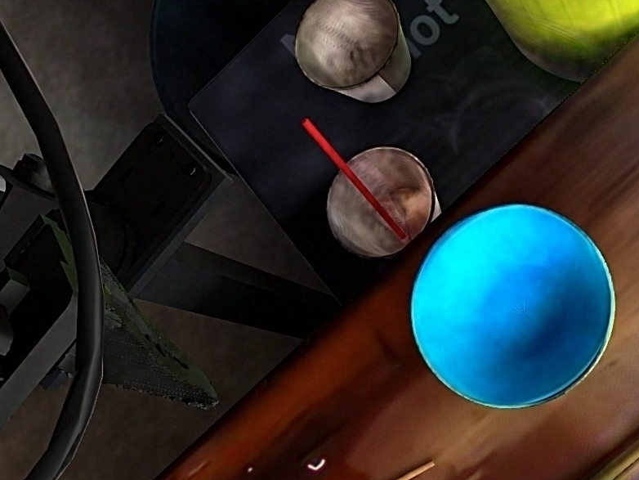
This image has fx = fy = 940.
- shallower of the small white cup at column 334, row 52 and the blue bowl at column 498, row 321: the blue bowl
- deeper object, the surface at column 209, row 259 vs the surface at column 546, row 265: the surface at column 209, row 259
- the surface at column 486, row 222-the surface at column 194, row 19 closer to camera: the surface at column 486, row 222
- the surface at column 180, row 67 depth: 121 centimeters
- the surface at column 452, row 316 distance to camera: 58 centimeters
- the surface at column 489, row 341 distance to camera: 59 centimeters
